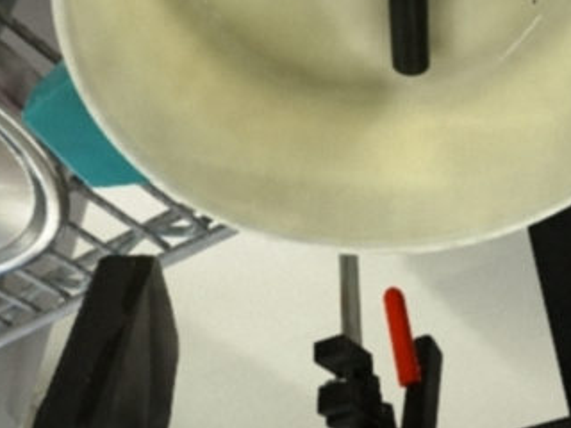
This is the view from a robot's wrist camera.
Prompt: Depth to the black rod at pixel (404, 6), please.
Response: roughly 18.1 cm

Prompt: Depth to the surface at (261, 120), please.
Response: roughly 20.1 cm

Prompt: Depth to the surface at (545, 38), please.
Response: roughly 19.3 cm

